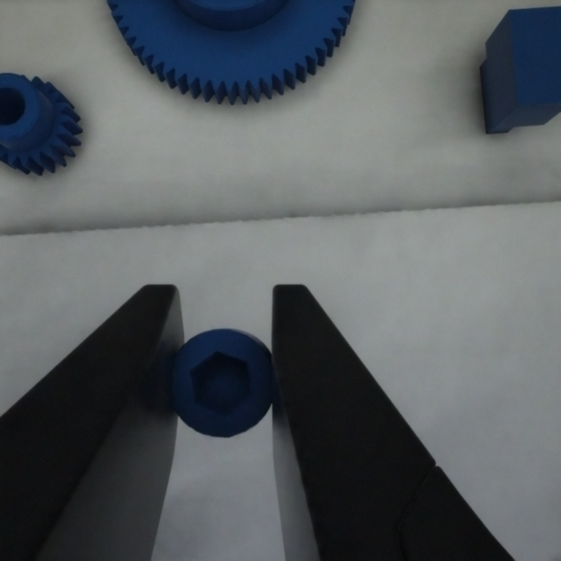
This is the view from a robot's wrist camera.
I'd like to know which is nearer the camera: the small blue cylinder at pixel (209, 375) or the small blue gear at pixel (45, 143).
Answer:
small blue cylinder
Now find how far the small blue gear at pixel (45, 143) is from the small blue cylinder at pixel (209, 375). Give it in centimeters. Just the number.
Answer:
9.7
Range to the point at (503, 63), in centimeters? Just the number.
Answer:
14.2
